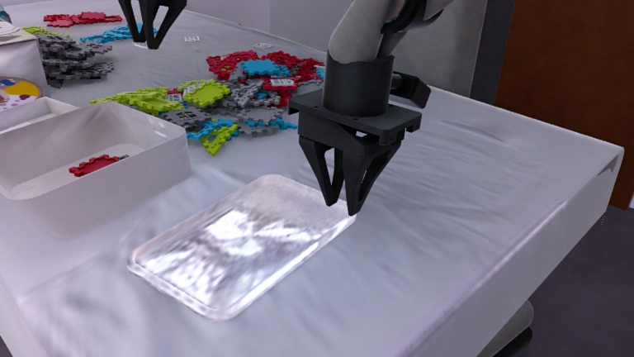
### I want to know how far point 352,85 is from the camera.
~40.9 centimetres

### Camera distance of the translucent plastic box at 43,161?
~56.9 centimetres

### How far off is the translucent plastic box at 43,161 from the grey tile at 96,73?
~31.0 centimetres

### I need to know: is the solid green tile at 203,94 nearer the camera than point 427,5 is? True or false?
False

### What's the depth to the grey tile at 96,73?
~83.3 centimetres

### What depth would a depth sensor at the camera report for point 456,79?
~89.2 centimetres

